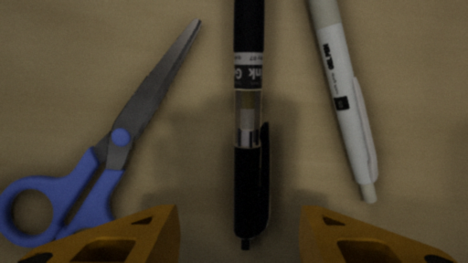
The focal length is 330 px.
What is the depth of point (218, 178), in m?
0.156
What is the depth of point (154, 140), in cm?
15.4
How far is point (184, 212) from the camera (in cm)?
16.1
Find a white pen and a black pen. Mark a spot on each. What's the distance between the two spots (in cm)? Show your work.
White pen: at (325, 33), depth: about 13.1 cm
Black pen: at (259, 140), depth: about 14.3 cm
Difference across the image: about 5.0 cm
Depth difference = 14.3 - 13.1 = 1.2 cm
Straight-line distance = sqrt(difference across the image^2 + depth difference^2) = sqrt(5.0^2 + 1.2^2) = 5.1 cm
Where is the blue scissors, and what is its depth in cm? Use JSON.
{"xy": [127, 128], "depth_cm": 14.9}
